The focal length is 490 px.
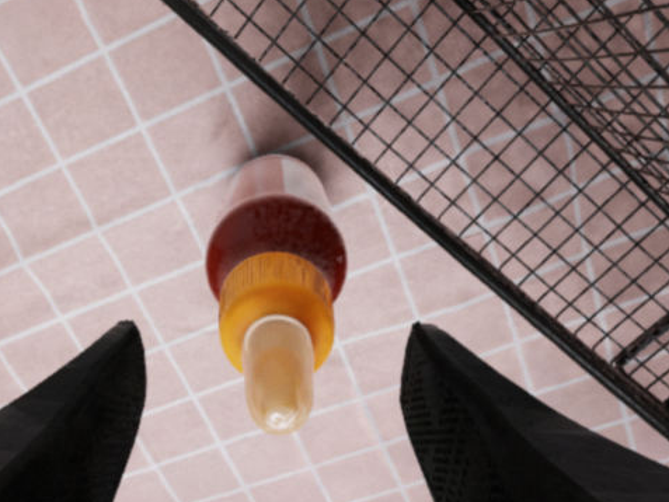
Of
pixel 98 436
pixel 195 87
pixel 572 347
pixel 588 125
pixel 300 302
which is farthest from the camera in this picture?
pixel 195 87

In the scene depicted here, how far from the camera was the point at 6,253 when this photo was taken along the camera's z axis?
0.800 ft

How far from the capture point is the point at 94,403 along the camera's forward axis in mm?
82

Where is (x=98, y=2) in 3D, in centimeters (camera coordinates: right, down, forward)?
(-11.0, -11.6, 21.0)

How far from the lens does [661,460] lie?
0.345 m

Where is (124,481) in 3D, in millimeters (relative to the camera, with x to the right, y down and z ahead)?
(-140, 154, 309)

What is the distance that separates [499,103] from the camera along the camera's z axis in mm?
251

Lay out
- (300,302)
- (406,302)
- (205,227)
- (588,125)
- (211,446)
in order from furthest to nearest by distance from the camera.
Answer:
(211,446) > (406,302) > (205,227) > (588,125) > (300,302)

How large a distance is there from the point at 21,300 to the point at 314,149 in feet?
0.615

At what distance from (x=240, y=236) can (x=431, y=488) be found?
87 millimetres

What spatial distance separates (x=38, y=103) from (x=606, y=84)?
23.8 centimetres

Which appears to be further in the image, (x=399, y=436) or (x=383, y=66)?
(x=399, y=436)

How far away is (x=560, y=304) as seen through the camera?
296mm

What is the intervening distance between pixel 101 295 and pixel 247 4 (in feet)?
0.565

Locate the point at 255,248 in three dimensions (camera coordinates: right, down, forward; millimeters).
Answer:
(-24, -1, 146)

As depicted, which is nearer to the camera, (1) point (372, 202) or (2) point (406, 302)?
(1) point (372, 202)

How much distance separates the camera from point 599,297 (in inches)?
11.72

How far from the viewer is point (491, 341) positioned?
299 mm

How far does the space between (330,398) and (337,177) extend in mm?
137

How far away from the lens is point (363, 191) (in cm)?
25.8

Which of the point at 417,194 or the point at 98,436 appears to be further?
the point at 417,194

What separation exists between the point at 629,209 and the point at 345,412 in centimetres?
19.0

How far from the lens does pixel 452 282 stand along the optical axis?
0.916ft
